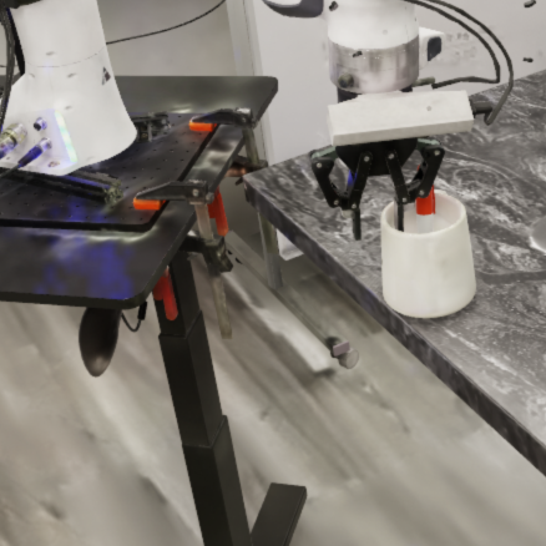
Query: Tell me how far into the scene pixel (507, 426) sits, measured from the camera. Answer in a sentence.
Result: The camera sees pixel (507, 426) at a depth of 4.0 feet.
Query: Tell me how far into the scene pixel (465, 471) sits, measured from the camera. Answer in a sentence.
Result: The camera sees pixel (465, 471) at a depth of 8.4 feet.
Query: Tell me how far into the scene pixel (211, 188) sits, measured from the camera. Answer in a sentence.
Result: The camera sees pixel (211, 188) at a depth of 5.5 feet.
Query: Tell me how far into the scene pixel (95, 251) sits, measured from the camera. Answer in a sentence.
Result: The camera sees pixel (95, 251) at a depth of 5.2 feet.
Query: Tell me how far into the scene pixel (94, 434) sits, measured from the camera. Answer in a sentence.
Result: The camera sees pixel (94, 434) at a depth of 9.2 feet.
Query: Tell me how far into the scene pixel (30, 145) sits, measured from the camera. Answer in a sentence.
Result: The camera sees pixel (30, 145) at a depth of 5.6 feet.
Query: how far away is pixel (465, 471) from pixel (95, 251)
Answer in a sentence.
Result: Taking depth into account, pixel (95, 251) and pixel (465, 471) are 4.0 feet apart.
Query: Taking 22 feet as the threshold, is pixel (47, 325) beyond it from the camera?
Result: No
